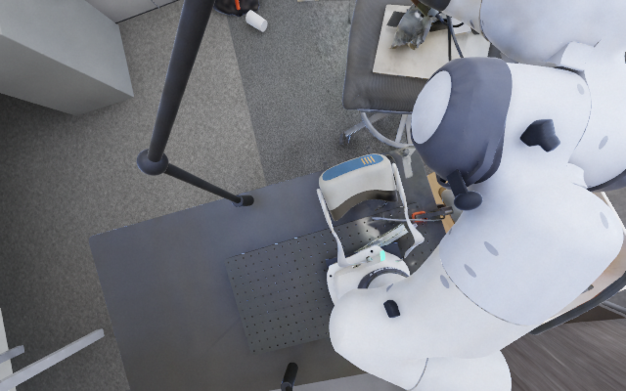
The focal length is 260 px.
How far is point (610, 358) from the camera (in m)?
0.921
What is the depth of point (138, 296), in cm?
86.3
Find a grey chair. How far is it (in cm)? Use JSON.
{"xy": [367, 94], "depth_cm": 78.0}
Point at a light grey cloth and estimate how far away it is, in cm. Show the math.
Location: (409, 35)
Edge pixels: (398, 24), (424, 40)
Apparent size = √((424 − 398)² + (40 − 24)²) = 31 px
True size ≈ 8.5 cm
Distance = focal length × true size / apparent size = 260 × 8.5 / 31 = 71.3 cm
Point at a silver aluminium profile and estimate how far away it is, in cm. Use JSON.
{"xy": [386, 237], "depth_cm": 72.5}
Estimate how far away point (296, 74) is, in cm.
158.5
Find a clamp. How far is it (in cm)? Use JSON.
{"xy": [449, 211], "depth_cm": 69.6}
